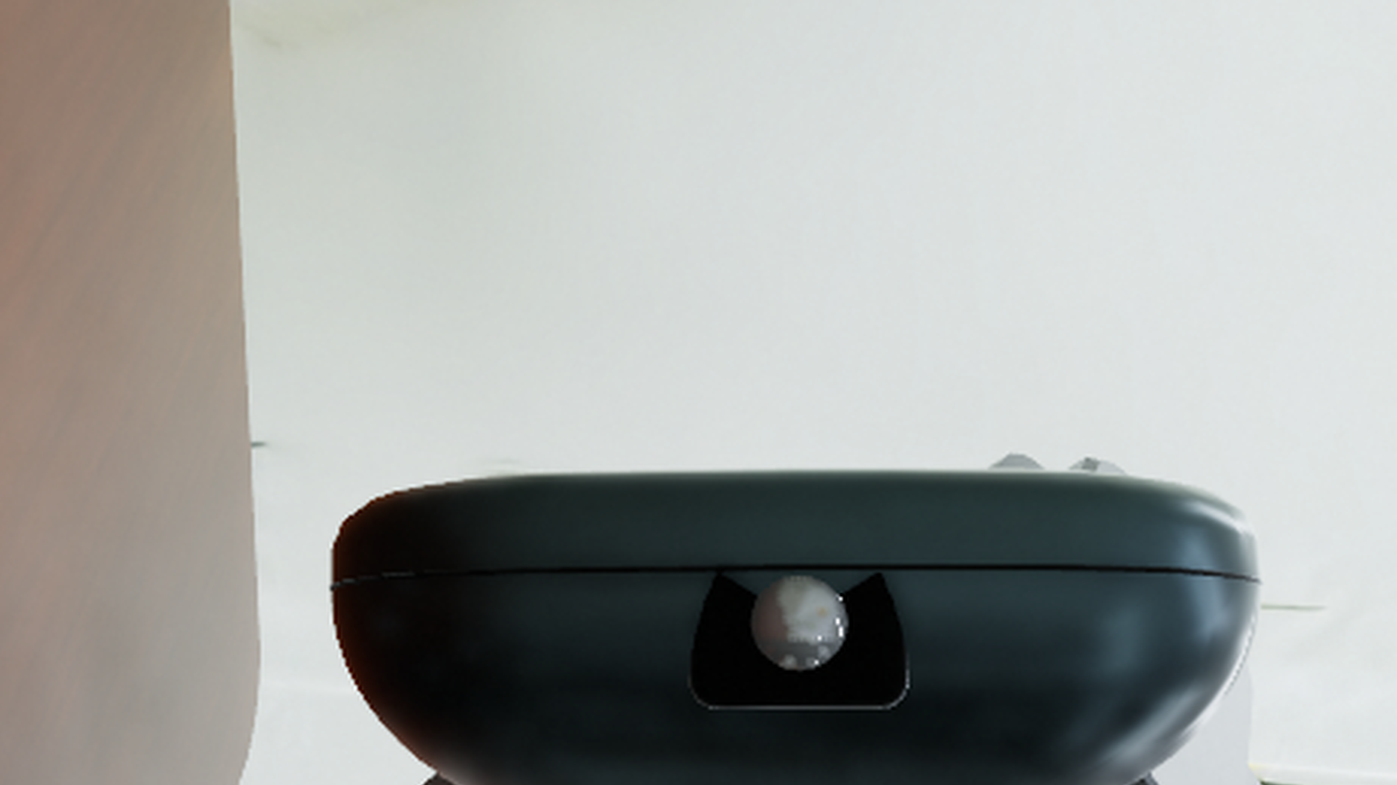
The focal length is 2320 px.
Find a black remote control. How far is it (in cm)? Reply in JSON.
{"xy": [940, 725], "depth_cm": 9.8}
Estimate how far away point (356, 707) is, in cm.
88.2
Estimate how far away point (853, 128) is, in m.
0.700
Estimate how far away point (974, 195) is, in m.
0.709
